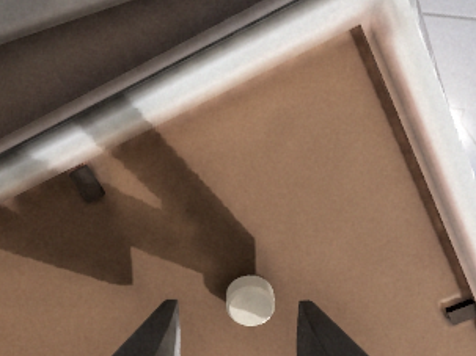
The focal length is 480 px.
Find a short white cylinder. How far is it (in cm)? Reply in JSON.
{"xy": [252, 306], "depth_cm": 11.4}
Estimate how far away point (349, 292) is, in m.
0.119
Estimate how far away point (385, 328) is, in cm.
12.3
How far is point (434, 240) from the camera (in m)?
0.113
